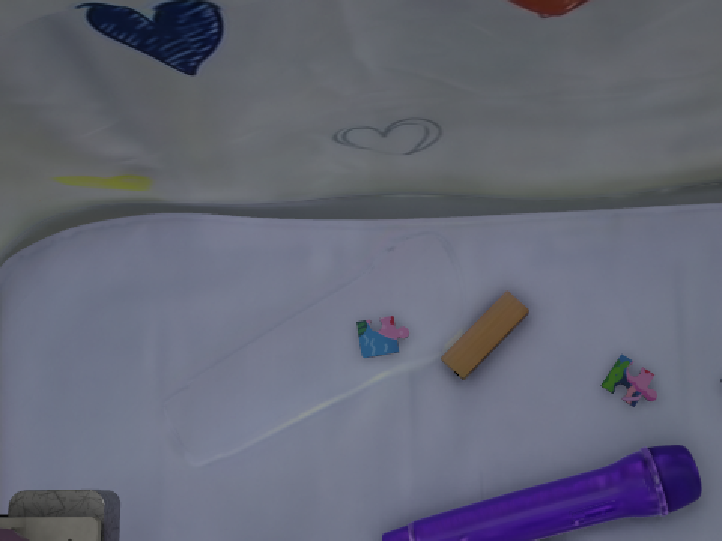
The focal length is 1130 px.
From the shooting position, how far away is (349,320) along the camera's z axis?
909 mm

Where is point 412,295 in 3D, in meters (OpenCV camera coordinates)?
(0.042, 0.020, 0.907)

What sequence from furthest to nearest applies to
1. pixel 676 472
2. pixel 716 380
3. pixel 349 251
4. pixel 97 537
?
pixel 349 251
pixel 716 380
pixel 676 472
pixel 97 537

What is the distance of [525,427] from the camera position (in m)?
0.87

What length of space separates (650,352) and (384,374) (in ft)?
0.68

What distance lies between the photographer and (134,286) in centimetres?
93.8

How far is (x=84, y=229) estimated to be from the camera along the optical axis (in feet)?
3.13

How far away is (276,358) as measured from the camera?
910mm

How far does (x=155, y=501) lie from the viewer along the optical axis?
2.940 ft

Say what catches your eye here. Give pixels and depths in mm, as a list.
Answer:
- light wooden block [509, 311]: 878 mm
- purple toy microphone [609, 499]: 811 mm

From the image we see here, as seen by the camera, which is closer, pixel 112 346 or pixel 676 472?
pixel 676 472

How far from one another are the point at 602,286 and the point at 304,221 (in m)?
0.25

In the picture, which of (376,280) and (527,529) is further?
(376,280)

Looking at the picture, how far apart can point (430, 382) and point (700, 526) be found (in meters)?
0.23

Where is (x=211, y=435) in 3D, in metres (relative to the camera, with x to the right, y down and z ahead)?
(-0.119, 0.131, 0.902)

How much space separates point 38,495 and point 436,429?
0.45 metres

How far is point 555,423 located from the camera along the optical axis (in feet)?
2.85

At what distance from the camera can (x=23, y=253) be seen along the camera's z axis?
3.140ft
